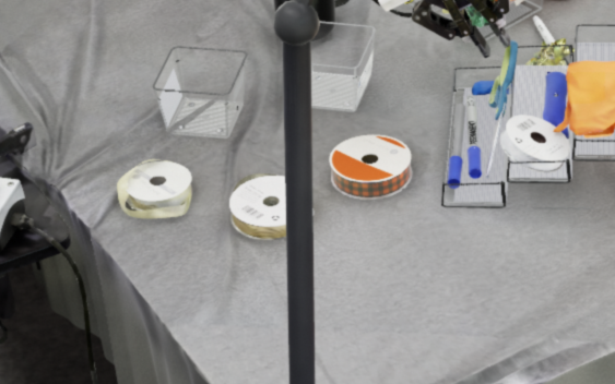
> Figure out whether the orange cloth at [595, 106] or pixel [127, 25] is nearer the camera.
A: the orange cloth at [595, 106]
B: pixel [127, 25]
A: the orange cloth at [595, 106]
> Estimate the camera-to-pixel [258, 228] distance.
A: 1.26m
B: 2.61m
B: 2.61m
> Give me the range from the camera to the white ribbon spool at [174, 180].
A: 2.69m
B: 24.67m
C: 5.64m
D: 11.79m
A: 2.69m
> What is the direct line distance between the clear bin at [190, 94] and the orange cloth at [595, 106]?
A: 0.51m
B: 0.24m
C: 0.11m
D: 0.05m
A: 0.51m
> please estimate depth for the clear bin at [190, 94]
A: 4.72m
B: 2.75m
B: 2.75m
